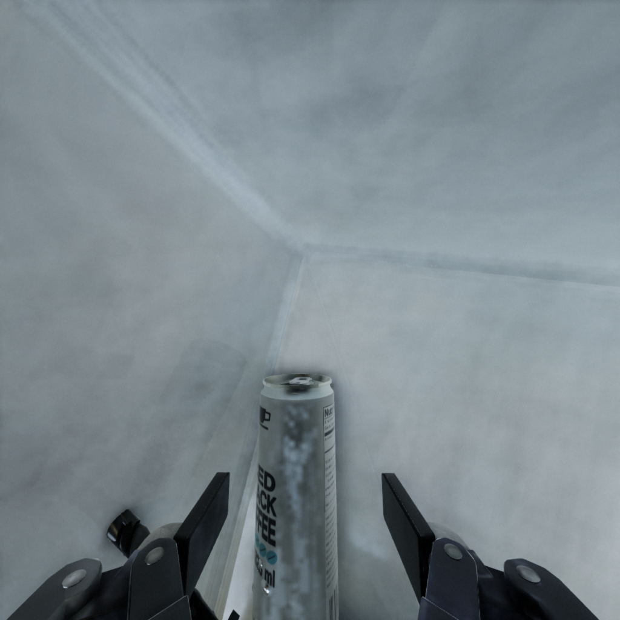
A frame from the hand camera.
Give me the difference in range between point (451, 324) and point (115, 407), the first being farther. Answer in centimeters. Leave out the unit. 7.2
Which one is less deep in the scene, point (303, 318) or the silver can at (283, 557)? silver can at (283, 557)
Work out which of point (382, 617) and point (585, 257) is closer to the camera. point (585, 257)
